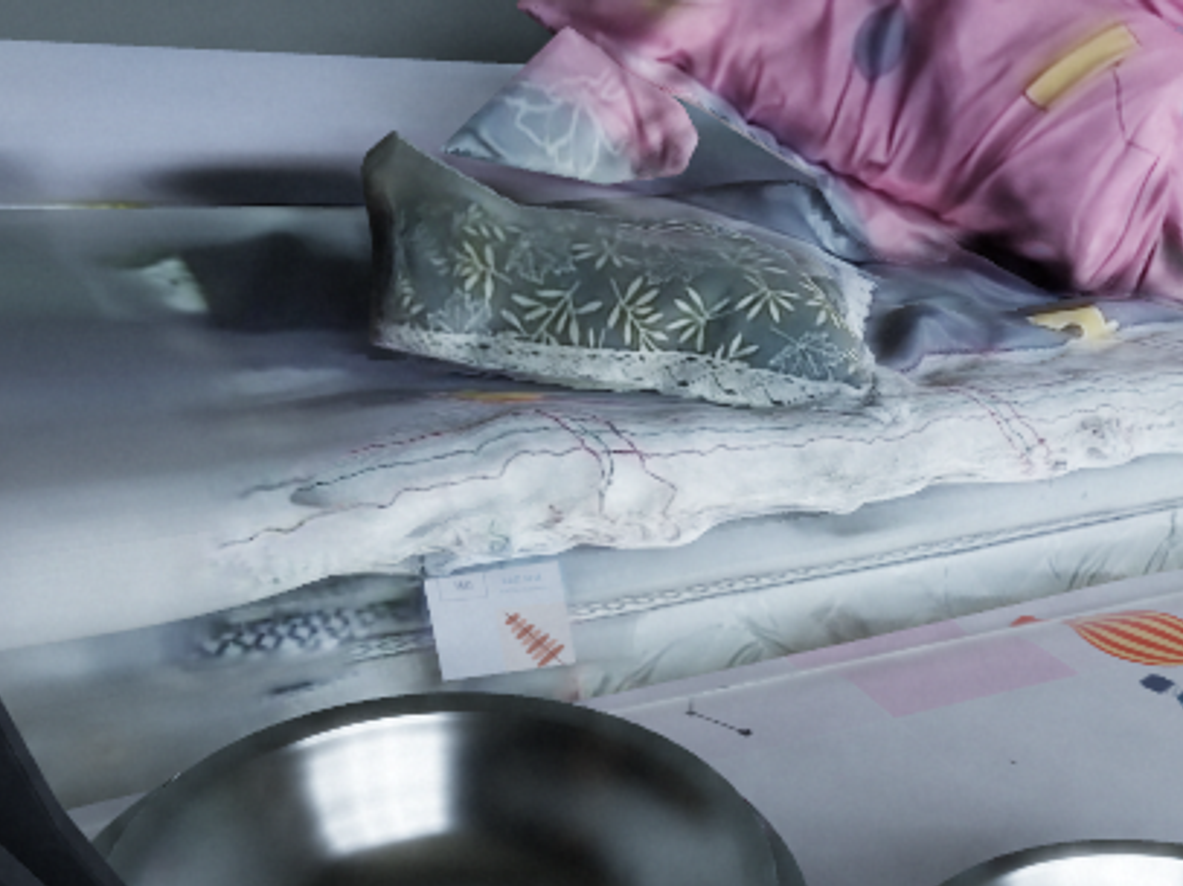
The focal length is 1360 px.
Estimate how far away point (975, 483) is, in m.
0.68
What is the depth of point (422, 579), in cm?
52.2
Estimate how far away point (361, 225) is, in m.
0.94
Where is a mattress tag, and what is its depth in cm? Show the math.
Pixel: (524, 599)
Opposite edges: (433, 631), (566, 612)
Apparent size = √((566 − 433)² + (631 − 612)²) = 134 px
Real size ≈ 5.2 cm
Depth = focal length × real size ÷ apparent size = 1360 × 5.2 ÷ 134 = 52.8 cm
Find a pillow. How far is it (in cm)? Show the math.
Pixel: (486, 262)
Opposite edges: (372, 234), (871, 375)
Apparent size = √((871 − 372)² + (375 − 234)²) = 519 px
Real size ≈ 24.8 cm
Depth = focal length × real size ÷ apparent size = 1360 × 24.8 ÷ 519 = 65.0 cm
